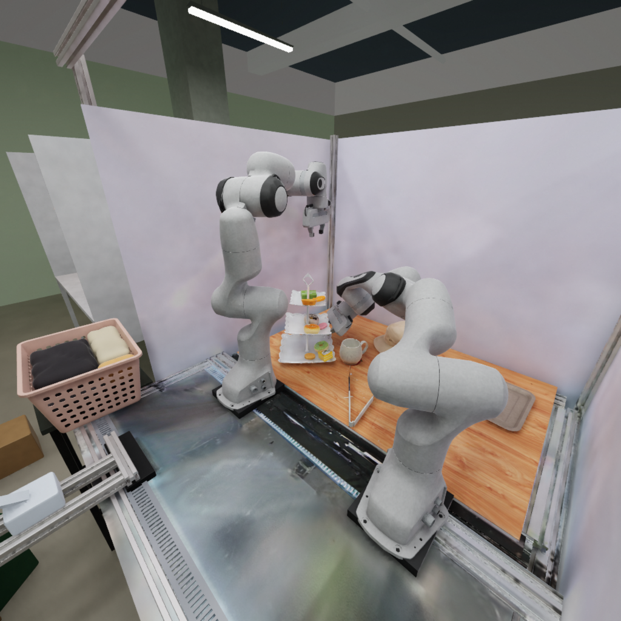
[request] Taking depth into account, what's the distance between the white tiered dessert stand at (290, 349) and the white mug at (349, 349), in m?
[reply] About 0.29 meters apart.
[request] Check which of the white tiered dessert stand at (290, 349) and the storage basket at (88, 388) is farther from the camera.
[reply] The farther one is the white tiered dessert stand.
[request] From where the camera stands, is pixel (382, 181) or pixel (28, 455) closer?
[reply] Pixel (382, 181) sits closer.
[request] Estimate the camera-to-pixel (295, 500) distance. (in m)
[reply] Roughly 0.71 meters.
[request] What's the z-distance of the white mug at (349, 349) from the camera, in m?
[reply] It's 1.18 meters away.
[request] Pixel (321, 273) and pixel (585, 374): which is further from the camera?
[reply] Pixel (321, 273) is the farther one.
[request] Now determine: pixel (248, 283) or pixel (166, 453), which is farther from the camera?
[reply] I think pixel (248, 283).
